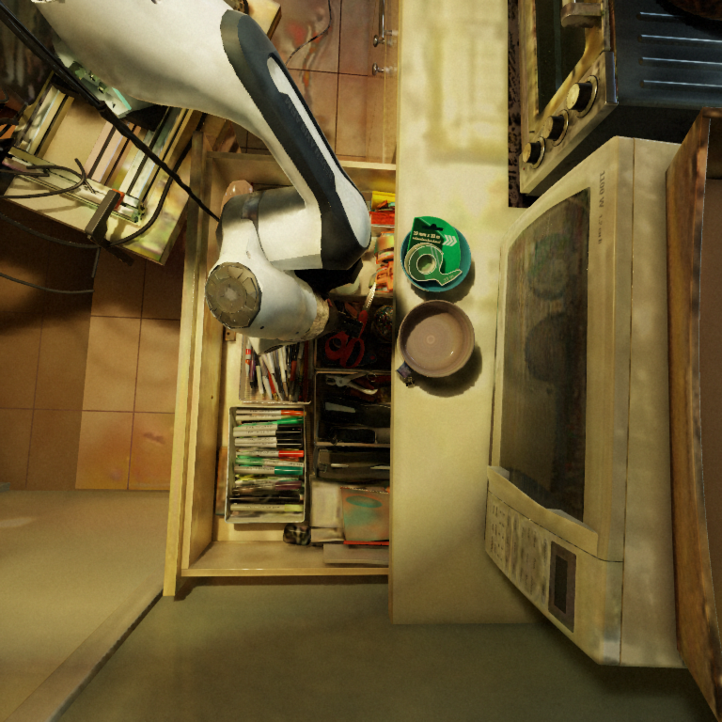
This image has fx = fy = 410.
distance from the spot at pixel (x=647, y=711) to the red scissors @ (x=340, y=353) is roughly 67.9 cm
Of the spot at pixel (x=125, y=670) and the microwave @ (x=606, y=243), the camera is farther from the spot at pixel (x=125, y=670).
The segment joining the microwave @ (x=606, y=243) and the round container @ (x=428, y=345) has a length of 29.5 cm.
